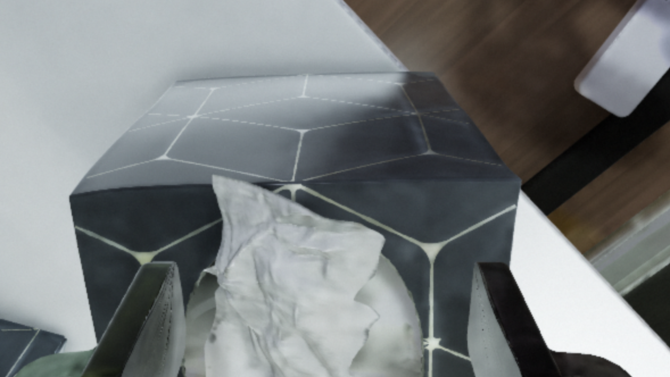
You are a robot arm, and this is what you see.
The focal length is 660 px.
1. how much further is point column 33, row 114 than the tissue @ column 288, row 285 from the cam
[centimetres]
14.7
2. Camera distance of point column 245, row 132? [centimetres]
20.1
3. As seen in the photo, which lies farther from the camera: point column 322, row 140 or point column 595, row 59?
point column 595, row 59
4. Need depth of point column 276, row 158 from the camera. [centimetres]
17.9
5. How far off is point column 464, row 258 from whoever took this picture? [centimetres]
17.0
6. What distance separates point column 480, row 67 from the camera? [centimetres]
103.5
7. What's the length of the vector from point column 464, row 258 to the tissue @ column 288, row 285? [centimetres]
5.3
